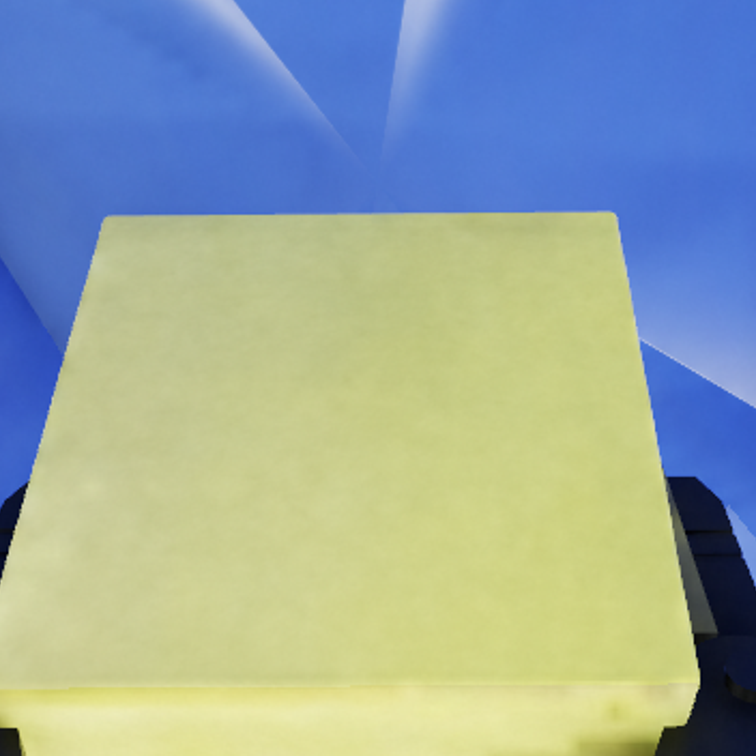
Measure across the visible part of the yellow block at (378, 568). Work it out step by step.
Actual size ≈ 5.7 cm
Edge pixels: (4, 568), (678, 568)
Size in the image = 678 - 4 = 674 px
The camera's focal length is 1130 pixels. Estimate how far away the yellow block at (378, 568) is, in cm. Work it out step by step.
Depth = focal length · actual size / size in the image = 1130 · 5.7 / 674 = 9.6 cm
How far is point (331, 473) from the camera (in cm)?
10.3
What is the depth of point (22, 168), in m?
0.19
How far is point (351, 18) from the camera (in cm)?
16.8
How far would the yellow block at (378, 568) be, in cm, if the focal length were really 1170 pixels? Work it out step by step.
Depth = focal length · actual size / size in the image = 1170 · 5.7 / 674 = 9.9 cm
